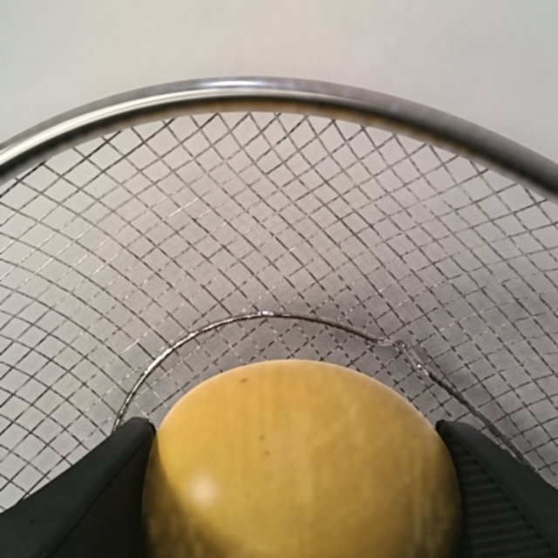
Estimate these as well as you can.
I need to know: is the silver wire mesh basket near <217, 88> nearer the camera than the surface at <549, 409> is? yes
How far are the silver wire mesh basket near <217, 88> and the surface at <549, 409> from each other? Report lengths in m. 0.139 m
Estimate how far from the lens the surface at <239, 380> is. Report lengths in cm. 11.1 cm
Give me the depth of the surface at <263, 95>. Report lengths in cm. 9.8 cm
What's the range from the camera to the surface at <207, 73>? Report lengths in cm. 16.4 cm
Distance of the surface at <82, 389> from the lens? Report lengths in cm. 17.3 cm
